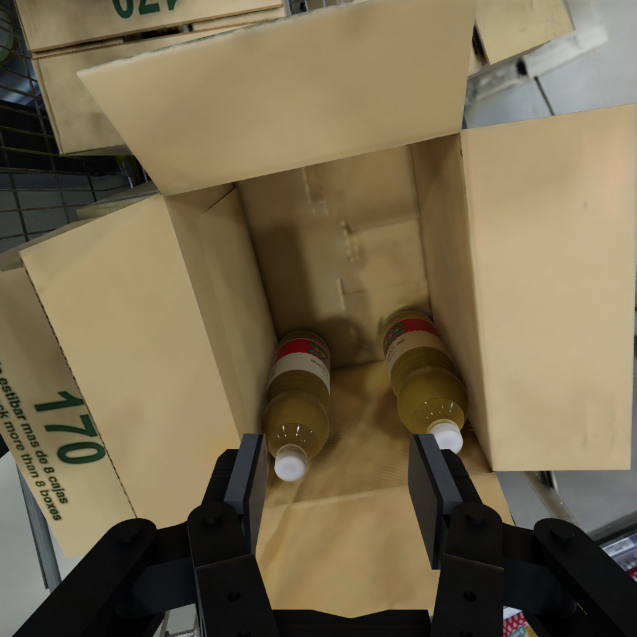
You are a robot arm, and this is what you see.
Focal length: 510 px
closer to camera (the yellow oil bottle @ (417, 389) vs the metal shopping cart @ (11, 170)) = the yellow oil bottle
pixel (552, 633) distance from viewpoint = 0.12 m
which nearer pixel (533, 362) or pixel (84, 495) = pixel (533, 362)
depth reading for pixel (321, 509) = 0.50 m
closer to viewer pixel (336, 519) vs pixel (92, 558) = pixel (92, 558)
